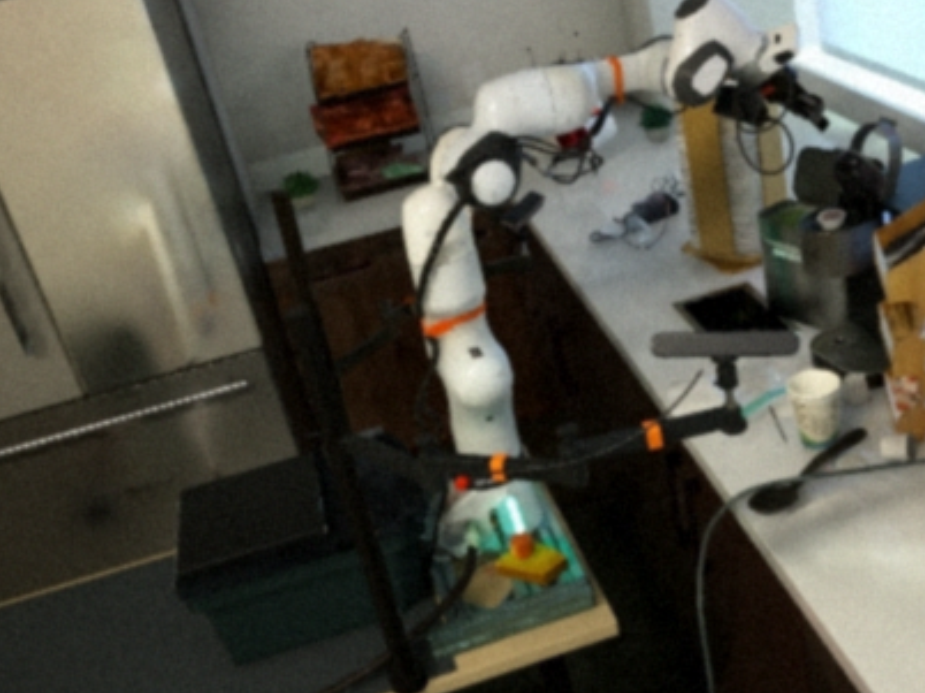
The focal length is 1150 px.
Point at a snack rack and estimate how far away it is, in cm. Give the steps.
Location: (362, 127)
Opposite edges: (354, 41), (383, 193)
Span in the image = sqrt((383 - 354)^2 + (193 - 41)^2) = 155 px
Real span ≈ 48.5 cm
Depth = focal length * real span / span in the image = 1150 * 48.5 / 155 = 359.8 cm
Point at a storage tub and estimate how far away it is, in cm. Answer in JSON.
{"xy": [254, 631], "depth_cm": 189.6}
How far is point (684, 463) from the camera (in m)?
2.229
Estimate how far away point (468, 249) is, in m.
1.827
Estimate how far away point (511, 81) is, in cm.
177.3
